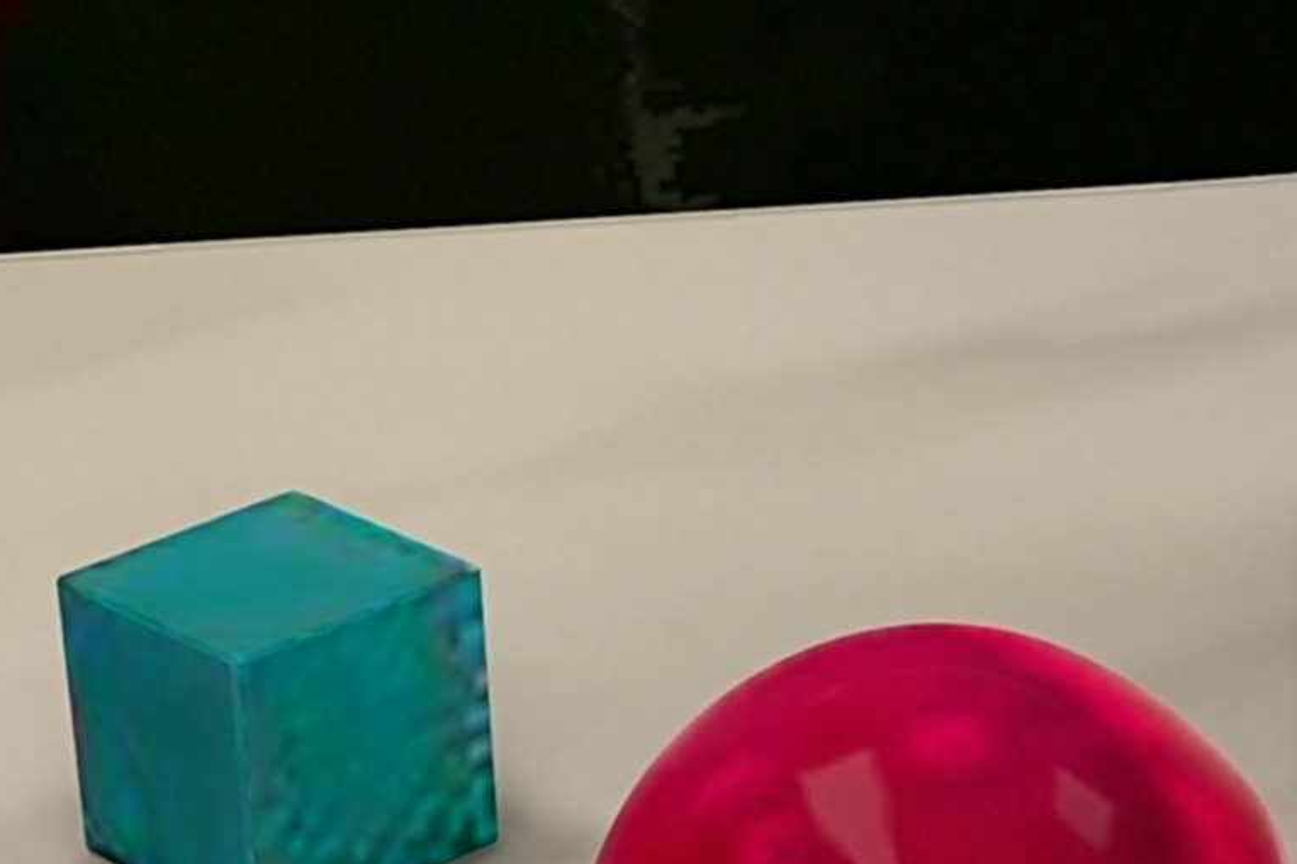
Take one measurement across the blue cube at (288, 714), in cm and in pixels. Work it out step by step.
Physical size ≈ 5.6 cm
Edge pixels: (73, 738), (488, 692)
Size in pixels = √((488 - 73)² + (738 - 692)²) = 418 px
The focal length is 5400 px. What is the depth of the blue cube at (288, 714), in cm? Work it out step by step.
Distance from the camera = focal length × physical size / size in pixels = 5400 × 5.6 / 418 = 72.3 cm
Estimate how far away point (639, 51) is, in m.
1.469
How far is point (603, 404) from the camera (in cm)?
86.2
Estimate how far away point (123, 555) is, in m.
0.719
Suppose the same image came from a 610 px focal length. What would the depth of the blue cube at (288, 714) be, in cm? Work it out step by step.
Distance from the camera = focal length × physical size / size in pixels = 610 × 5.6 / 418 = 8.2 cm
